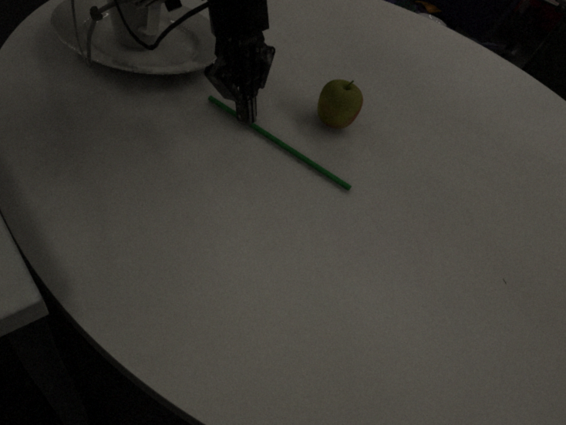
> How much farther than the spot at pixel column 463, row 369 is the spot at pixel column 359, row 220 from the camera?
about 10.1 centimetres
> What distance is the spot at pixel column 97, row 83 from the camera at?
about 52.3 centimetres
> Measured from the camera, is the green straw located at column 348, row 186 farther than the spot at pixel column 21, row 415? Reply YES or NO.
NO
